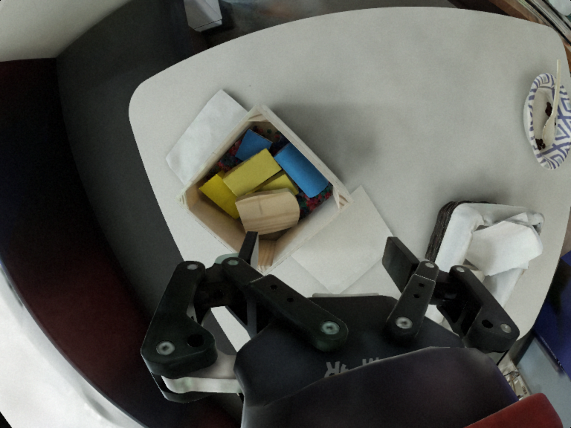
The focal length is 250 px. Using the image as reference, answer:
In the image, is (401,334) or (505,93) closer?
(401,334)

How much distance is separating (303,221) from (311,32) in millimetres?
227

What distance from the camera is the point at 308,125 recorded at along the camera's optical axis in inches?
10.55

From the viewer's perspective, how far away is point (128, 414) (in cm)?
54.5

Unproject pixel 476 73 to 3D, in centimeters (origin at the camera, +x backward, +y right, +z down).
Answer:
(-21.8, 25.5, -18.8)

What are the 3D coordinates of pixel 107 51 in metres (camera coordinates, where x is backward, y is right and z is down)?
(-0.442, -0.489, -0.446)

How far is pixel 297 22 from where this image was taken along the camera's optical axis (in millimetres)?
222

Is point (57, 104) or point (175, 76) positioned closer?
point (175, 76)

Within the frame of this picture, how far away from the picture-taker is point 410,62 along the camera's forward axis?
0.228 metres

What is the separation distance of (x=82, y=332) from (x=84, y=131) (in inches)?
23.56

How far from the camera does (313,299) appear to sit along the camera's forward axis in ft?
0.302

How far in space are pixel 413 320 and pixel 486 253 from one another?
12.24 inches

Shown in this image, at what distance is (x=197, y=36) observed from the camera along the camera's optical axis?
0.736 meters

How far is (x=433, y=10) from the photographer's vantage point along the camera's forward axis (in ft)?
0.638

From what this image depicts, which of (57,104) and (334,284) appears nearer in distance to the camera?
(334,284)

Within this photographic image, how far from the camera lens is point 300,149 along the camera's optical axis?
0.713ft

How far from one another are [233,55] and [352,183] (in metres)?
0.211

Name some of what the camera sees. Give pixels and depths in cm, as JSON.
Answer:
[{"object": "cream spoon", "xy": [548, 129], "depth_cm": 21.9}, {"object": "wooden box", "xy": [279, 241], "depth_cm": 30.9}, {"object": "wooden block", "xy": [265, 211], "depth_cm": 27.9}, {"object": "yellow block", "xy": [253, 176], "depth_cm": 26.2}, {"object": "blue block", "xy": [245, 151], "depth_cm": 26.1}]
